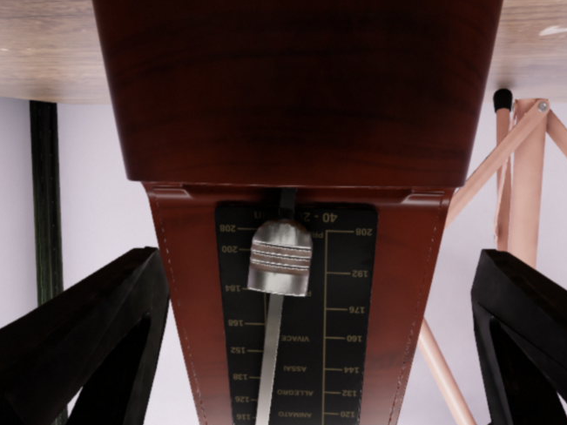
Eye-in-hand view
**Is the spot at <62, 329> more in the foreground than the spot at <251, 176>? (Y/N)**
Y.

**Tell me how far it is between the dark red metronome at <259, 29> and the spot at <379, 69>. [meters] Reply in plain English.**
It comes to 0.025 meters.

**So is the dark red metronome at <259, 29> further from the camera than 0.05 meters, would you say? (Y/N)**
Y.

